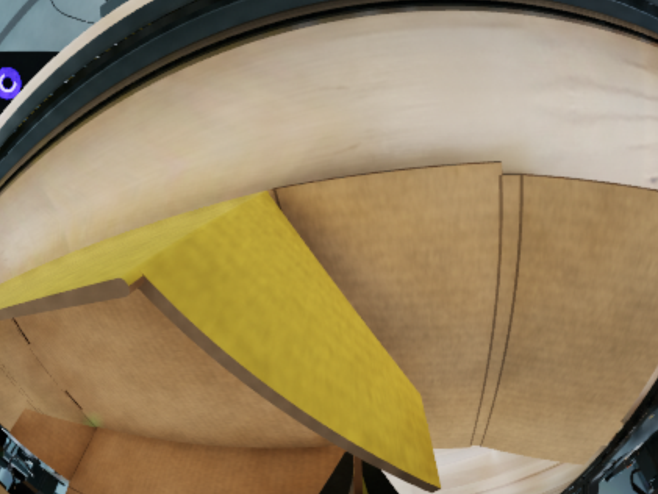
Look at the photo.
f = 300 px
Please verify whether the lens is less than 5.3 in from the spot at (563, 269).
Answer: yep
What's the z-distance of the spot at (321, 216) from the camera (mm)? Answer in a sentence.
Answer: The spot at (321, 216) sits 92 mm from the camera.
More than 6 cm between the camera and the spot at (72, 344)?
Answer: yep
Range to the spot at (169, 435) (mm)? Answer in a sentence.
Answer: The camera sees the spot at (169, 435) at a depth of 167 mm.
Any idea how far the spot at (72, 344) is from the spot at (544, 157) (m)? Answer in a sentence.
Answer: Between the spot at (72, 344) and the spot at (544, 157), the distance is 0.259 m.
